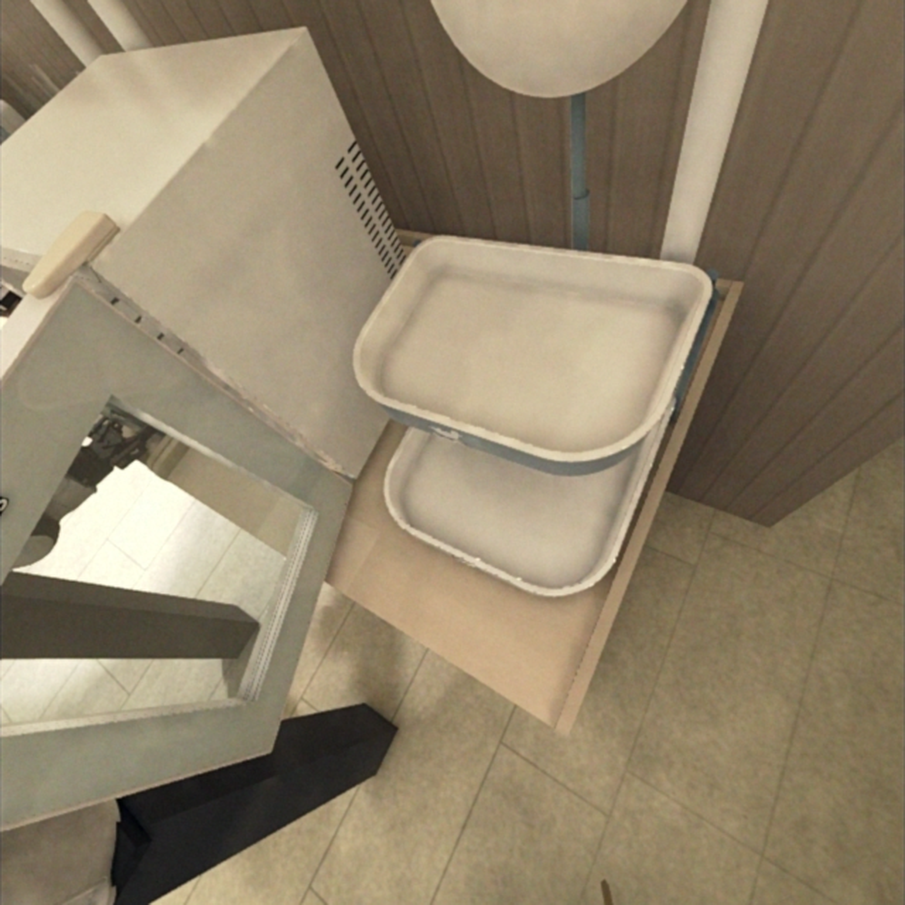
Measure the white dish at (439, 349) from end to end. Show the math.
Real span ≈ 34.3 cm
Opposite edges: (360, 331), (681, 369)
Span in pixels = √((681 - 360)² + (369 - 331)²) = 323 px
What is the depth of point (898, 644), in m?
1.122
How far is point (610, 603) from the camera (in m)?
0.523
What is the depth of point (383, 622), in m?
1.497
